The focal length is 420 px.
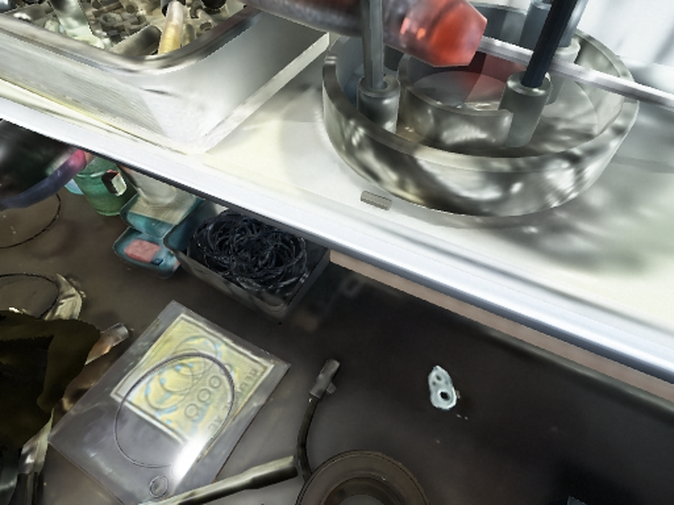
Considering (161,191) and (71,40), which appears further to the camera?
(161,191)

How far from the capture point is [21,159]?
28.3 cm

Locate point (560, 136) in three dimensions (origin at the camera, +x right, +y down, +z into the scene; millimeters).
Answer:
(80, -42, 149)

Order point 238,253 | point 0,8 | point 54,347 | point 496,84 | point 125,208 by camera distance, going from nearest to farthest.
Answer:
point 496,84 < point 0,8 < point 54,347 < point 238,253 < point 125,208

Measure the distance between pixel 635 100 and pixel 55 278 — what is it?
0.521 m

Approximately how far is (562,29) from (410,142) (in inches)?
2.05

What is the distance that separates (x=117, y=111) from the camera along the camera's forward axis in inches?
6.41

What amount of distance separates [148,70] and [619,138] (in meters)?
0.143

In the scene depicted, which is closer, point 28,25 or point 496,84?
point 28,25

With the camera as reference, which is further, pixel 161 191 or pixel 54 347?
pixel 161 191

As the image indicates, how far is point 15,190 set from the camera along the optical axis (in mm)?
285

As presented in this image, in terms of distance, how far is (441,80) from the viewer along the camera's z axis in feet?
0.566

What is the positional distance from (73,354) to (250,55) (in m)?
0.312

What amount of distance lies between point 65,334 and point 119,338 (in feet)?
0.200

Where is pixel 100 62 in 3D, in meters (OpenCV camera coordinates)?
(-0.071, -0.057, 0.125)

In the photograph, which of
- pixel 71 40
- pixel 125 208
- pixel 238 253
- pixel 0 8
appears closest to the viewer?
pixel 71 40

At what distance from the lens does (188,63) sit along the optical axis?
0.127 meters

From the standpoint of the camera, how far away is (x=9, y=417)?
12.98 inches

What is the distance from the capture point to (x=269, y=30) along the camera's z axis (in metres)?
0.163

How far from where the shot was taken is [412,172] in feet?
0.421

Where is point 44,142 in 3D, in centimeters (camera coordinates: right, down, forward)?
(-20.8, -7.8, 29.4)

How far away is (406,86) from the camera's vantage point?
0.485 feet

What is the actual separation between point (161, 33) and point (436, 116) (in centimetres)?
12.6
